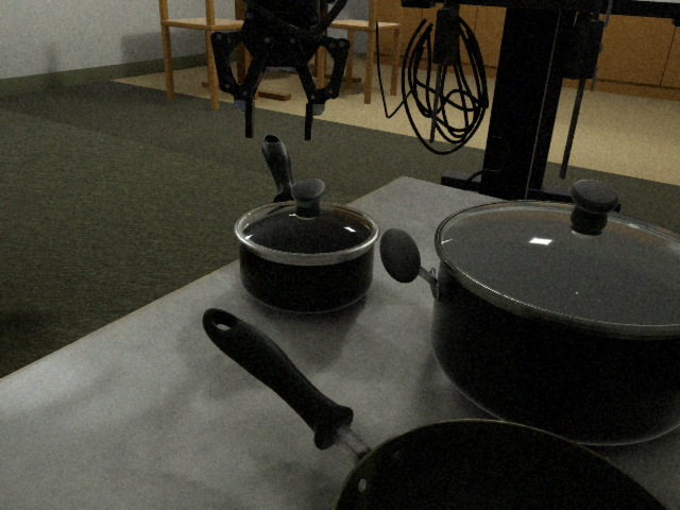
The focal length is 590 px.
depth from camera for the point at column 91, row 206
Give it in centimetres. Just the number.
202.1

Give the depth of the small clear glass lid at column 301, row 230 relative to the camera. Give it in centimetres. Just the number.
57.9

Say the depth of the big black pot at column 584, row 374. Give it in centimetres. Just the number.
40.2

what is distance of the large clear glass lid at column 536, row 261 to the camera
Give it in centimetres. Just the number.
43.4

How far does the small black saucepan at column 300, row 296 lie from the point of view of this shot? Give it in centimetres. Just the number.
57.5

